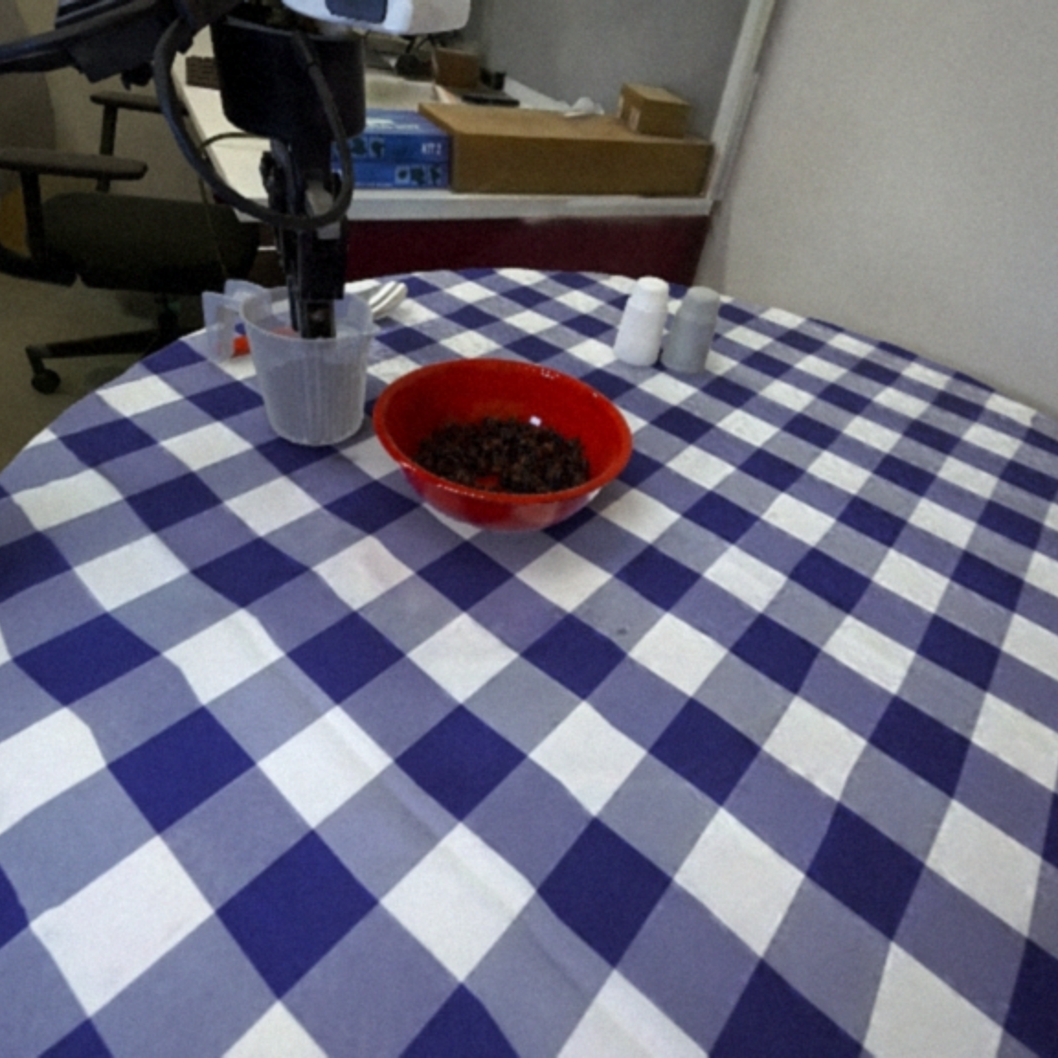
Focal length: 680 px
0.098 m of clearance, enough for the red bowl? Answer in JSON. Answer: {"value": false}
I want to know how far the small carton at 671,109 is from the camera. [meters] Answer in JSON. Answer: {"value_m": 1.094}
